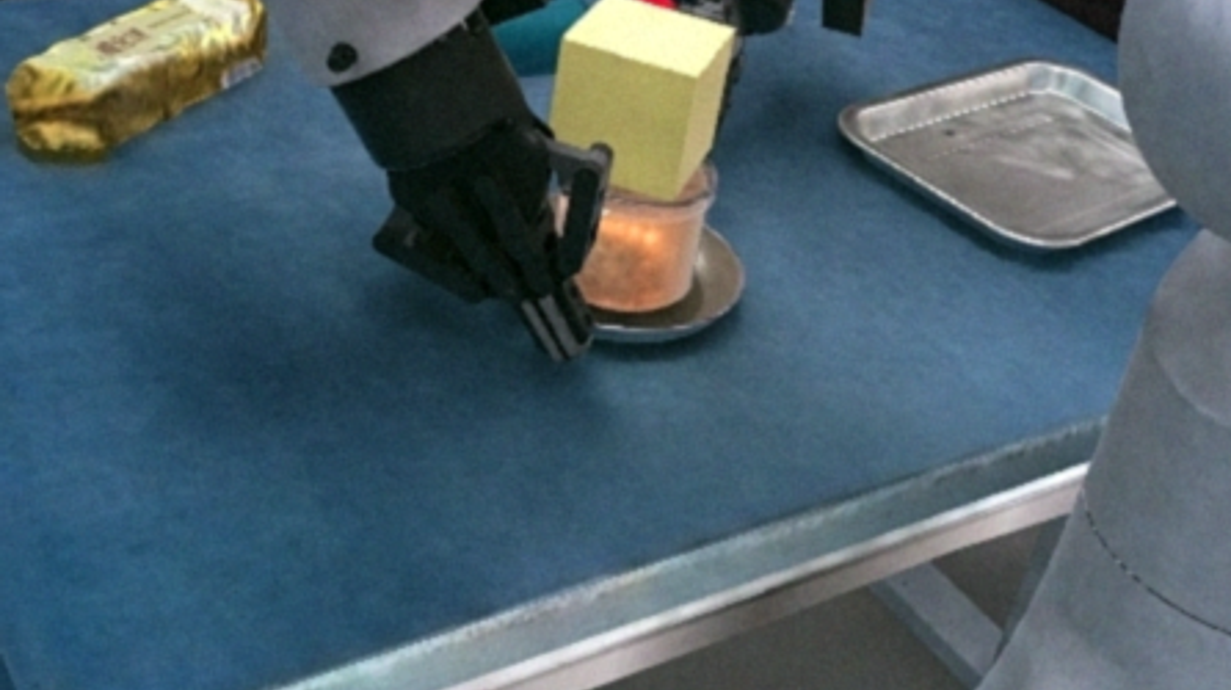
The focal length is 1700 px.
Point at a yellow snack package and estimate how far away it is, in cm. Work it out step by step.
Pixel: (216, 45)
Opposite edges: (118, 17), (163, 121)
Apparent span = √((163 - 118)² + (121 - 17)²) = 113 px
Physical span ≈ 6.5 cm
Distance = focal length × physical span / apparent span = 1700 × 6.5 / 113 = 97.8 cm
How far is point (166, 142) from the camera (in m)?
0.943
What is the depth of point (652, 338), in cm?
84.8
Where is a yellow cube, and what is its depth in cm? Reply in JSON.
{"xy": [658, 114], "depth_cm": 82.6}
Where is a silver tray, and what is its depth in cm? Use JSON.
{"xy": [1030, 147], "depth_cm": 113.9}
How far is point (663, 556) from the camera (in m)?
0.729
